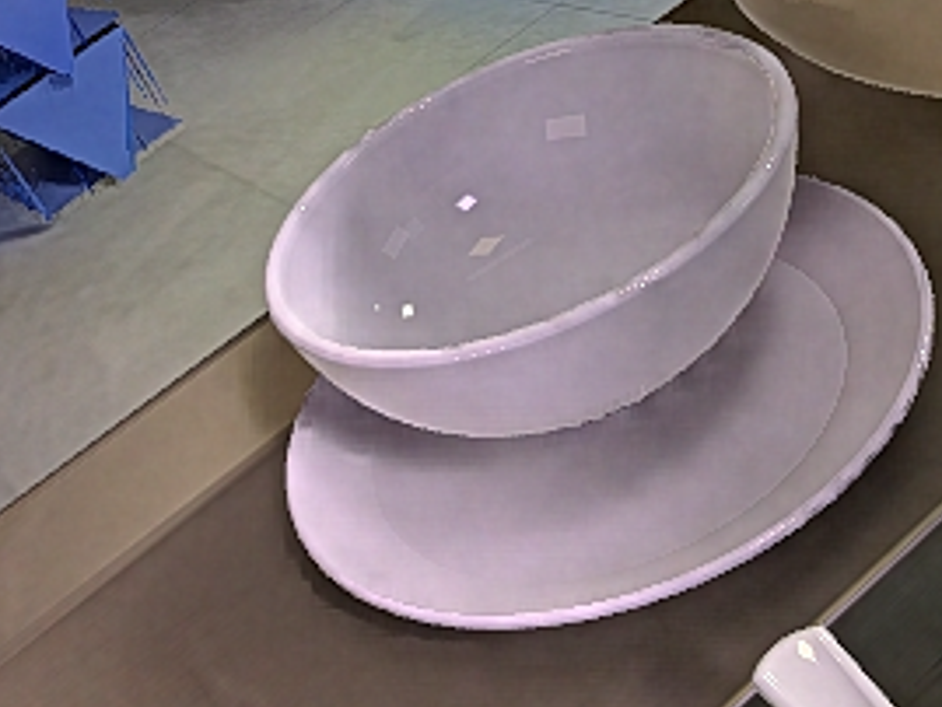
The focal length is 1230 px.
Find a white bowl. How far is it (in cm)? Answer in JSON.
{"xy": [607, 278], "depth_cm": 29.3}
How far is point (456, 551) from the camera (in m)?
0.26
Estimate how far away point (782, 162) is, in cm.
22.6
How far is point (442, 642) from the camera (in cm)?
24.9
